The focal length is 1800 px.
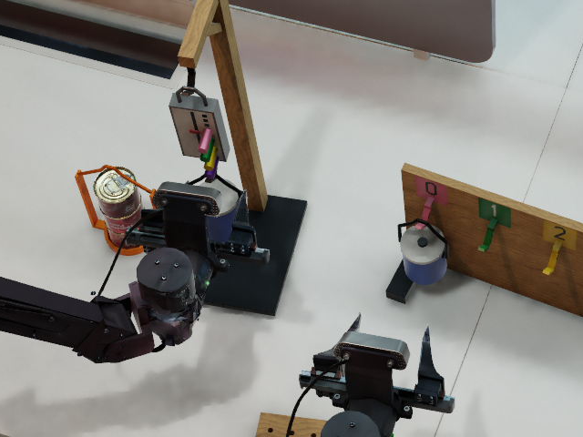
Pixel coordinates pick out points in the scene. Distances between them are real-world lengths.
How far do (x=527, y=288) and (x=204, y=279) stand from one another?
41.6 centimetres

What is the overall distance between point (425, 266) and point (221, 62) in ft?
1.151

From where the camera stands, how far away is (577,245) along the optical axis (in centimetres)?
206.6

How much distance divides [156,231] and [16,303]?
247 mm

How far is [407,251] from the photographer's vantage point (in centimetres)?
216.0

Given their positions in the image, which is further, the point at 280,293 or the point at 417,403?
the point at 280,293

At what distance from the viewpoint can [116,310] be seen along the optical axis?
1996 mm

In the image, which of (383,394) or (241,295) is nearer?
(383,394)

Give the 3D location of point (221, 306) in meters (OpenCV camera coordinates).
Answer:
(-0.087, 0.110, 2.251)

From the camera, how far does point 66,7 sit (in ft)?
8.400

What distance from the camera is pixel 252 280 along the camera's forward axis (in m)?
2.261

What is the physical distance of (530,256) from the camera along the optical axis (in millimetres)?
2133

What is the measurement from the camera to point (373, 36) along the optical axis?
2434 mm

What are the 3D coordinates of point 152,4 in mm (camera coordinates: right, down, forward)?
(-193, -298, 2503)

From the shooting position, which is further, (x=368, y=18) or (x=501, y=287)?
(x=368, y=18)

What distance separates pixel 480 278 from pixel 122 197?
0.454m

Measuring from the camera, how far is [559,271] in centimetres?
213.1
